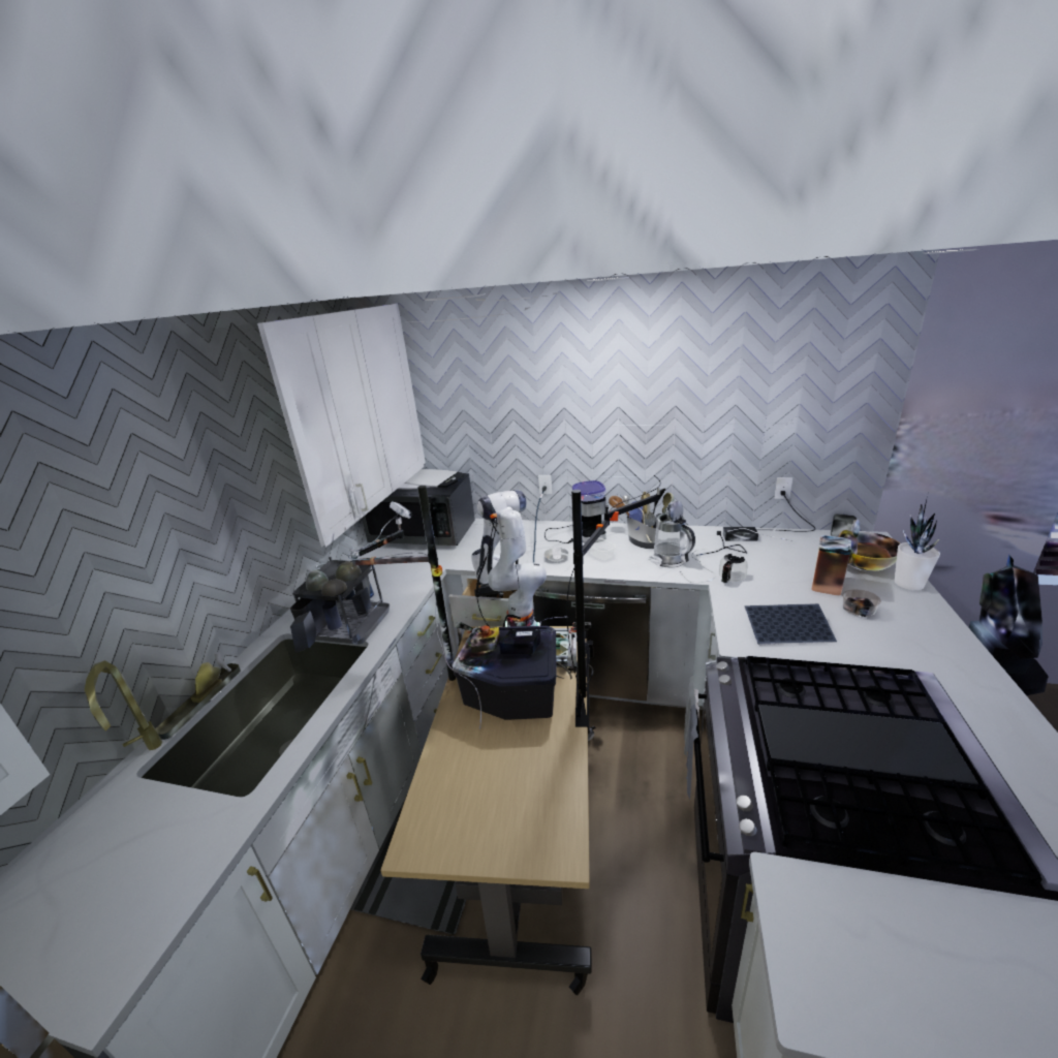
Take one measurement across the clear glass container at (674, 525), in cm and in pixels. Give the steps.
Actual size ≈ 32.1 cm
Endpoints: (674, 501), (674, 563)
Size in the image = 563 - 501 = 62 px
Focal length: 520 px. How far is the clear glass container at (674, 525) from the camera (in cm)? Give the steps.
Distance = focal length * actual size / size in the image = 520 * 32.1 / 62 = 269.2 cm
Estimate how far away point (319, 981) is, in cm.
192.2
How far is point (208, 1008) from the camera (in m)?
1.387
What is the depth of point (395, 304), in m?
2.771
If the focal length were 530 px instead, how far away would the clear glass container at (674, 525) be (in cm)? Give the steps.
Distance = focal length * actual size / size in the image = 530 * 32.1 / 62 = 274.4 cm
